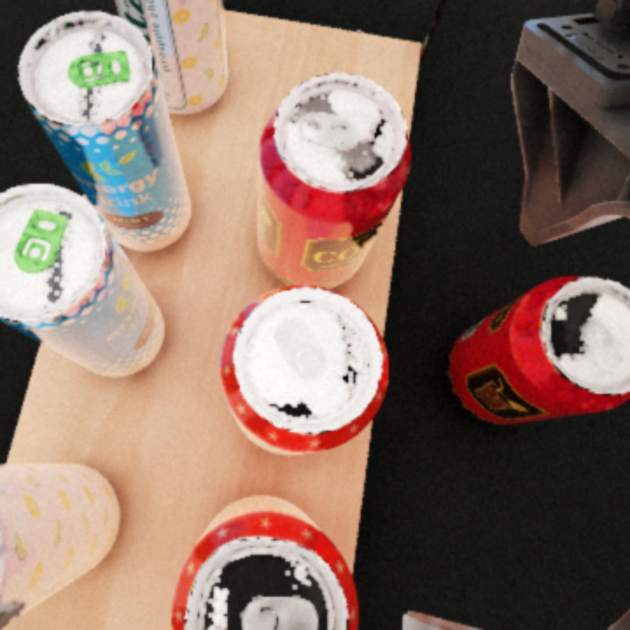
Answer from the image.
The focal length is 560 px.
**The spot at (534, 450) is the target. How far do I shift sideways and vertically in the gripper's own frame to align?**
Right by 18.1 centimeters and down by 7.6 centimeters.

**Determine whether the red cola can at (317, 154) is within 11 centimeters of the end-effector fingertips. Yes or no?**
No.

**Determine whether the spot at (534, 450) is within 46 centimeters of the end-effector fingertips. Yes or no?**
Yes.

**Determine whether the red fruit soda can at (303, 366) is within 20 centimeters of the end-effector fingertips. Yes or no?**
Yes.

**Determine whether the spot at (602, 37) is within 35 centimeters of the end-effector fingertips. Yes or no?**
Yes.

